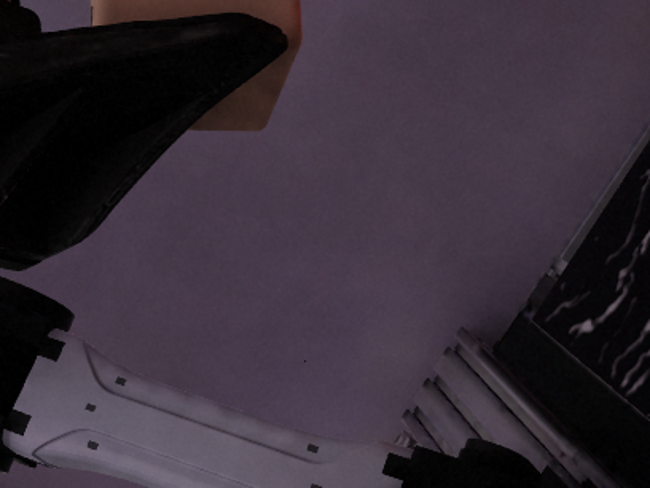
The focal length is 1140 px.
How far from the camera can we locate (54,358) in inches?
22.20

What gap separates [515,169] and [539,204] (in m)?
0.036

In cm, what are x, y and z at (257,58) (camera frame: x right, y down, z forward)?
(-1.3, -3.6, 21.9)

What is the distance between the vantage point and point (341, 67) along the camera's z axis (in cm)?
79.4

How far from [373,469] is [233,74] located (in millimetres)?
338

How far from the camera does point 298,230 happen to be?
0.824 metres

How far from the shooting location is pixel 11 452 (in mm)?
571

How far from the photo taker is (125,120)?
234 millimetres

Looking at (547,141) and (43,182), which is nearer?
(43,182)

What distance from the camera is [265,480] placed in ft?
1.742

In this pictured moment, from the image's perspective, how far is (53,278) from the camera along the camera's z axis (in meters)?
0.786

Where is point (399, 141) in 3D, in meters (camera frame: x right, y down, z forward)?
(0.053, -0.074, 0.823)

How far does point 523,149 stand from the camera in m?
0.851

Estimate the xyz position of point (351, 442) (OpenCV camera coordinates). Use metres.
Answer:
(0.012, 0.094, 0.538)

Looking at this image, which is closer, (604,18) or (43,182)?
(43,182)

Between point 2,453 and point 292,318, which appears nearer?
point 2,453

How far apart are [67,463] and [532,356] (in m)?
0.369

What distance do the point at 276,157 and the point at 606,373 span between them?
266 millimetres

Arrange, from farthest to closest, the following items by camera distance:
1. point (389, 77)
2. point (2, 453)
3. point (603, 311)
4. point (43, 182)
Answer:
point (389, 77)
point (603, 311)
point (2, 453)
point (43, 182)

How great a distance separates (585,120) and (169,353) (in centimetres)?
35.2

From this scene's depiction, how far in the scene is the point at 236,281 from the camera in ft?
2.704

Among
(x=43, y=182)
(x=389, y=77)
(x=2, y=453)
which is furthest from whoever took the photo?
(x=389, y=77)

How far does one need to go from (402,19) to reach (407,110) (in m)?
0.065
